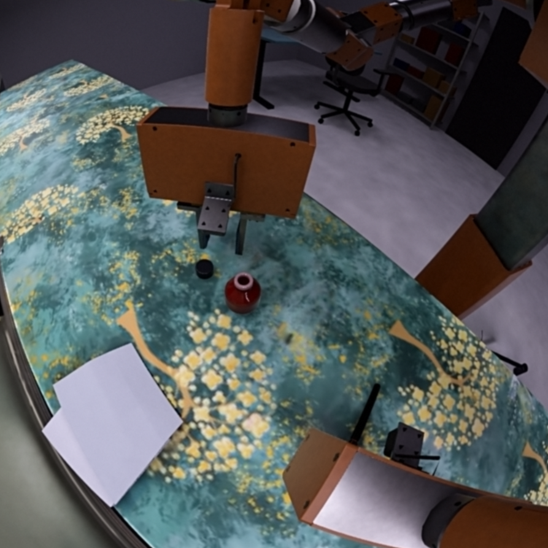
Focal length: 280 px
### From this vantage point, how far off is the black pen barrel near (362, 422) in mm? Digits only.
285

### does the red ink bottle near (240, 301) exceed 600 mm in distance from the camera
no

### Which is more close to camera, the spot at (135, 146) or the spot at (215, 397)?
spot at (215, 397)

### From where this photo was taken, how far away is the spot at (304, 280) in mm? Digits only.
396

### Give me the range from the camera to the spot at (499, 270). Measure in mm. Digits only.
374

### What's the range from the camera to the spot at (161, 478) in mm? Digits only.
232

